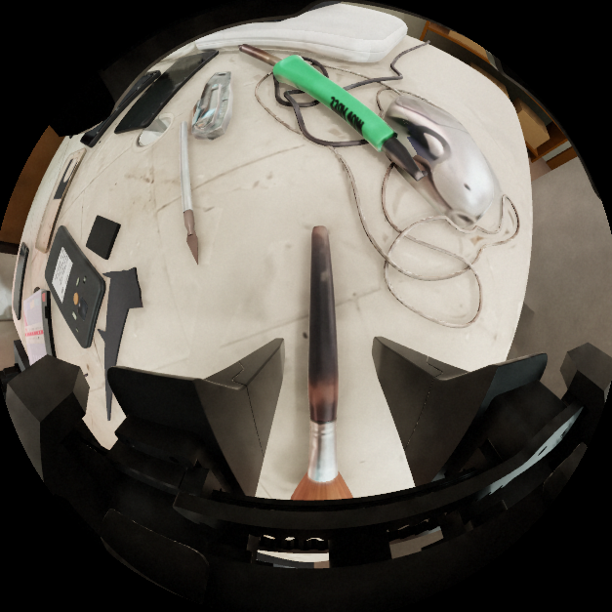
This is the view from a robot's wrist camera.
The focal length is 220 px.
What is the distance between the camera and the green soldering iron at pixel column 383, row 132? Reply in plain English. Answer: It's 103 millimeters away.
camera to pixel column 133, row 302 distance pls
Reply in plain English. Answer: About 130 millimeters.
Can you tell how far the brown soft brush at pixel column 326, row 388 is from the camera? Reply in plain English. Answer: Estimated at 110 millimeters.
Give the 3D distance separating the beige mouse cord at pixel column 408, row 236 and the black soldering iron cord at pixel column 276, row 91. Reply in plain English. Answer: 171 millimeters or so.
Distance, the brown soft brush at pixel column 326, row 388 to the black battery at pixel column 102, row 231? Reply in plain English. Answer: Estimated: 228 millimeters.
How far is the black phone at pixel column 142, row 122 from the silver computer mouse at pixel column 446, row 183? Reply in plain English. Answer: Around 292 millimeters.
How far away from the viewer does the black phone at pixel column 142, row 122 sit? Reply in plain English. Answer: About 125 millimeters from the camera.
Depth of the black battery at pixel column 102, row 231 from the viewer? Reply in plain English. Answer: That's 128 millimeters.
